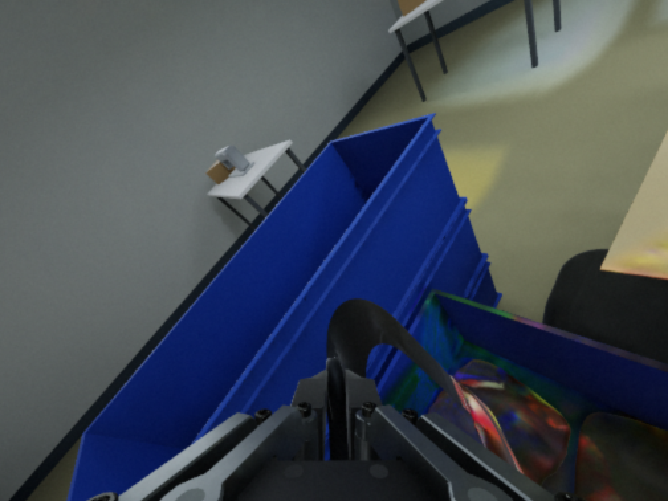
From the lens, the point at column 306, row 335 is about 23.2 inches away.
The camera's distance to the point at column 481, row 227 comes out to 63.8 inches.
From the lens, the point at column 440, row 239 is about 33.3 inches away.
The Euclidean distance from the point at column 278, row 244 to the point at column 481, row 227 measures 51.7 inches.
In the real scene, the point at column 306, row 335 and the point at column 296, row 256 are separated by 20.7 inches, point to point.
